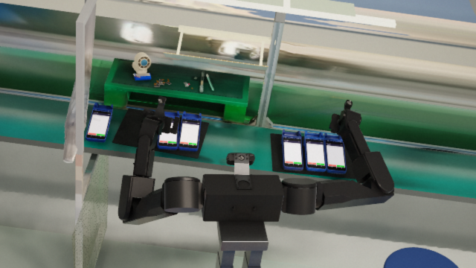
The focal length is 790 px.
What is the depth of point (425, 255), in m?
3.19
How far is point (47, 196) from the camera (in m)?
3.90
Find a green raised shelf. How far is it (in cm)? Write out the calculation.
Location: (235, 108)
Edges: (105, 81), (248, 100)
Size in pixels = sqrt((248 - 105)^2 + (100 - 81)^2) = 144 px
Real size ≈ 60.8 cm
Distance from the camera = focal length * real size / size in pixels = 790 * 60.8 / 144 = 333.6 cm
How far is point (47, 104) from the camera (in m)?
3.32
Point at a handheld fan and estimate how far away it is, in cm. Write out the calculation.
Location: (139, 62)
Edges: (136, 72), (146, 53)
Size in pixels = sqrt((146 - 136)^2 + (72 - 53)^2) = 21 px
Real size ≈ 9.5 cm
Distance from the camera = focal length * real size / size in pixels = 790 * 9.5 / 21 = 357.4 cm
